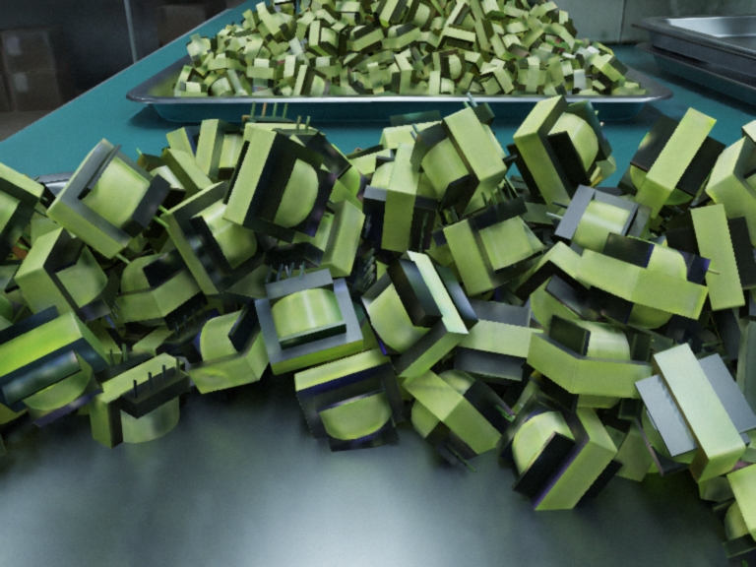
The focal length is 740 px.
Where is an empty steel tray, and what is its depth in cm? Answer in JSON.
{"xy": [730, 29], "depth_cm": 73.6}
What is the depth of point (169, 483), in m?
0.172
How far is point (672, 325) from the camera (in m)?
0.167
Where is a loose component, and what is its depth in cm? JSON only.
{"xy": [673, 289], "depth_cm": 16.1}
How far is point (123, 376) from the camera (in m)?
0.188
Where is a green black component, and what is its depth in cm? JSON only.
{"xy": [436, 308], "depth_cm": 17.1}
